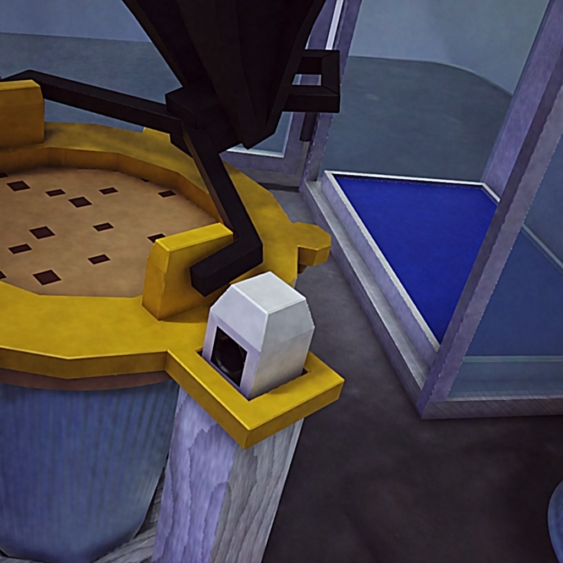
Let me know whether the ring at (62, 335) is farther from the camera than 0.2 meters. Yes or no? Answer: no
Does point (225, 86) lie beyond 0.24 meters of the camera? Yes or no? Answer: no
Which of point (337, 385) and point (96, 547) is the camera farther from? Answer: My answer is point (96, 547).
